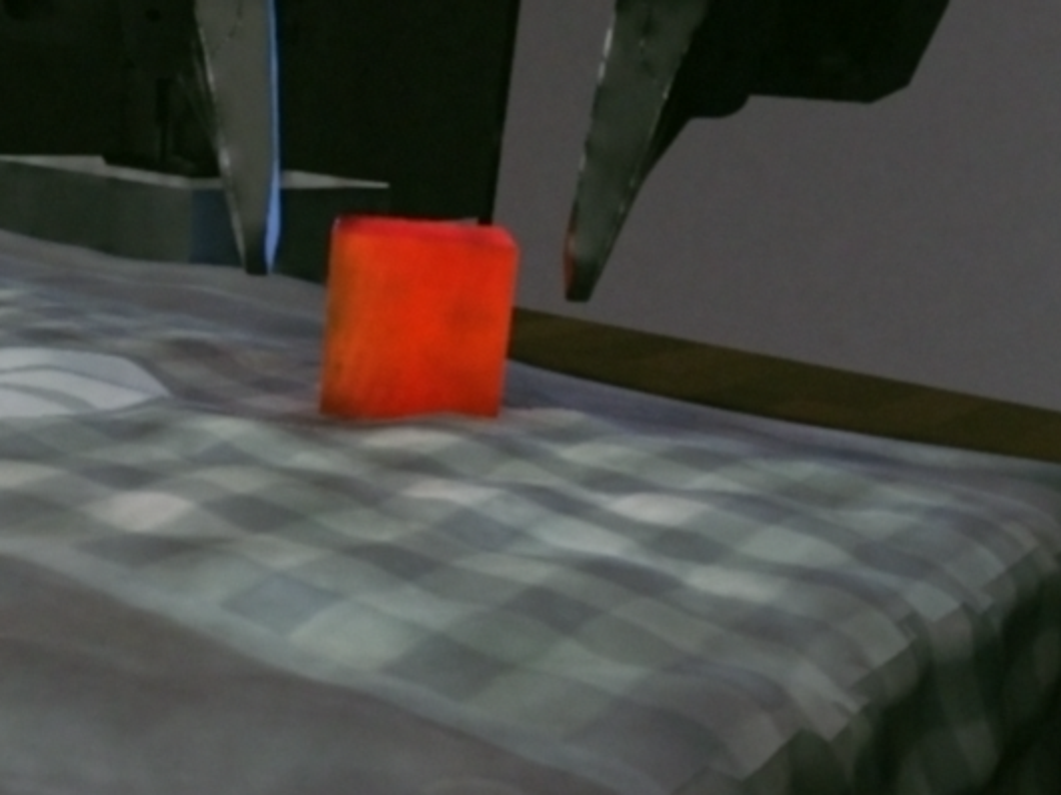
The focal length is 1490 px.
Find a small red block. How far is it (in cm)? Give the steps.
Pixel: (403, 333)
Endpoints: (326, 314), (508, 329)
Size in the image = √((508 − 326)² + (329 − 314)²) = 183 px
Actual size ≈ 3.0 cm
Distance = focal length × actual size ÷ size in the image = 1490 × 3.0 ÷ 183 = 24.4 cm
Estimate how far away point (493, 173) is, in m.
1.783
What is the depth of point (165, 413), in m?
0.227
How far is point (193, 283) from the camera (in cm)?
35.7
